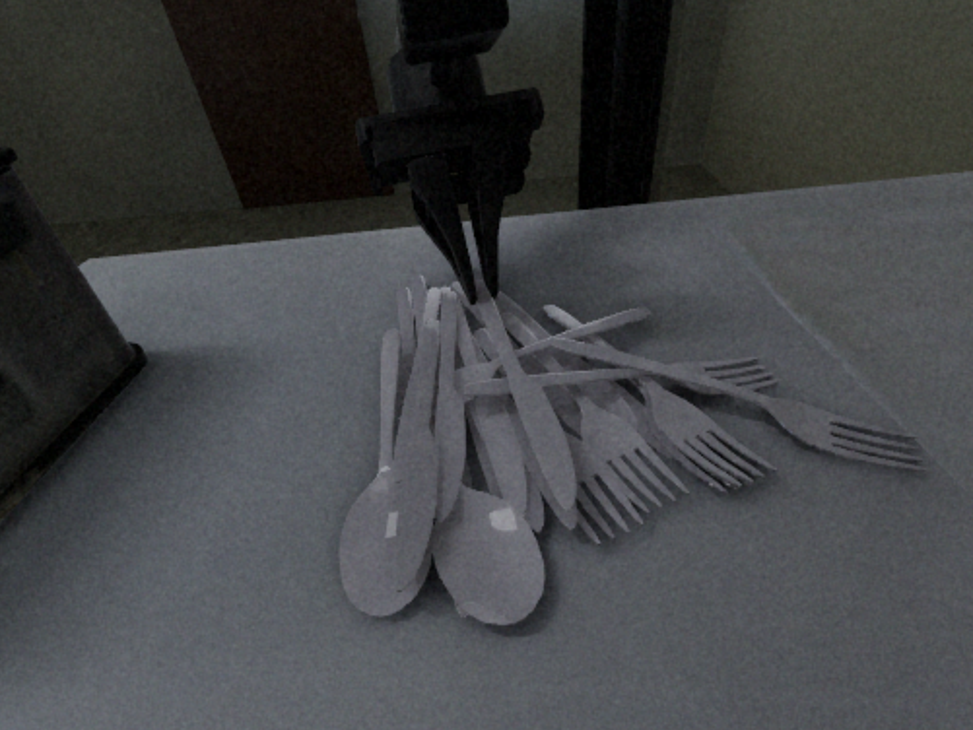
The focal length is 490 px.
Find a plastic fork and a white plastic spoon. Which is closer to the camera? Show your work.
Plastic fork: at (805, 424), depth ≈ 20.6 cm
White plastic spoon: at (472, 554), depth ≈ 18.0 cm
Depths: 18.0 < 20.6
Closer: white plastic spoon
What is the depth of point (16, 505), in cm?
22.9
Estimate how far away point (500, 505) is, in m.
0.190
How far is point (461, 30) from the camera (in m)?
0.190
